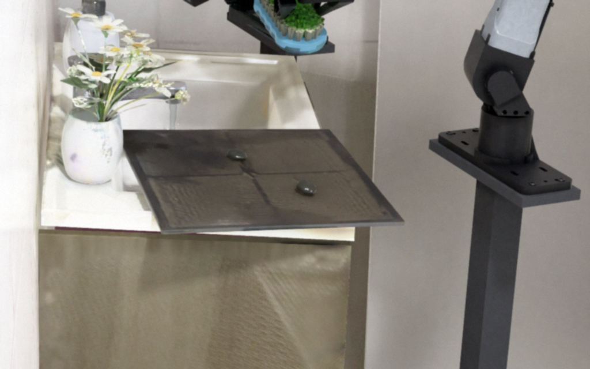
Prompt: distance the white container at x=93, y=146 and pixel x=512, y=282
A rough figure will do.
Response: The distance of the white container at x=93, y=146 from pixel x=512, y=282 is about 0.5 metres.

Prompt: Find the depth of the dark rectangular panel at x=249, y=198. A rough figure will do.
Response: The z-distance from the camera to the dark rectangular panel at x=249, y=198 is 1.9 metres.

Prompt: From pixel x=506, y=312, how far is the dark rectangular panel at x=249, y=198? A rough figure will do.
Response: Taking depth into account, pixel x=506, y=312 and the dark rectangular panel at x=249, y=198 are 0.4 metres apart.

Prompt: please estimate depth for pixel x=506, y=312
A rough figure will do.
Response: In camera coordinates, pixel x=506, y=312 has a depth of 2.1 metres.

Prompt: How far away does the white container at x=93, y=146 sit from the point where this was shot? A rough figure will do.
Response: The white container at x=93, y=146 lies at roughly 1.9 metres from the camera.

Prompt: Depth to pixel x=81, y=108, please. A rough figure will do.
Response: In camera coordinates, pixel x=81, y=108 has a depth of 1.9 metres.

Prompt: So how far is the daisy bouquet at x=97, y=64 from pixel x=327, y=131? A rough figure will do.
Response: Pixel x=327, y=131 lies at a distance from the daisy bouquet at x=97, y=64 of about 0.3 metres.

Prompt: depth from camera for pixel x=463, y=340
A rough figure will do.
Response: Pixel x=463, y=340 is at a depth of 2.1 metres.

